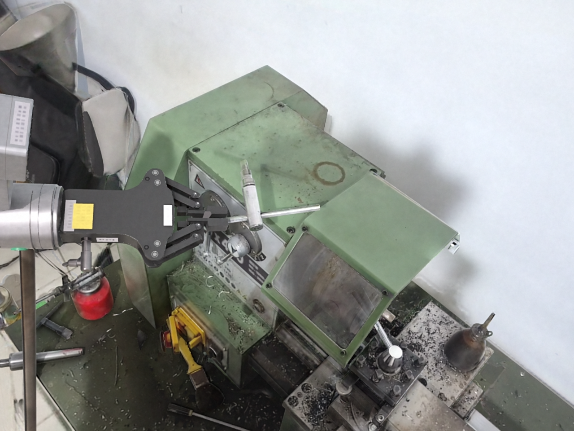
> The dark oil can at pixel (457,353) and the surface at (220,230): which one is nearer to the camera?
the surface at (220,230)
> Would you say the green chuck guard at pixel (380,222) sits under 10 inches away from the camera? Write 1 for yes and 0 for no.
0
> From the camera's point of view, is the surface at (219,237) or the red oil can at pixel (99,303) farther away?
the red oil can at pixel (99,303)
